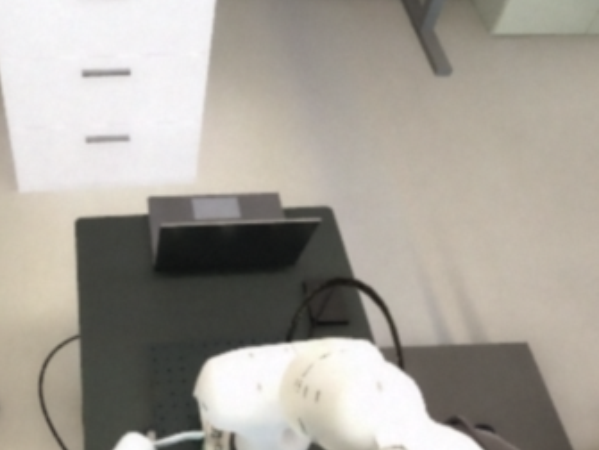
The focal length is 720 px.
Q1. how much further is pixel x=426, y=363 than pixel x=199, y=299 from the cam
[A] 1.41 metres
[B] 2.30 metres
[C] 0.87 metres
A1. C

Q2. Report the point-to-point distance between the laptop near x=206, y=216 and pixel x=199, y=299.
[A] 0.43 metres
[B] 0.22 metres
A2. B

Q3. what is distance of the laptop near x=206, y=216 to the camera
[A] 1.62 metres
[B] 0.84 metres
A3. A

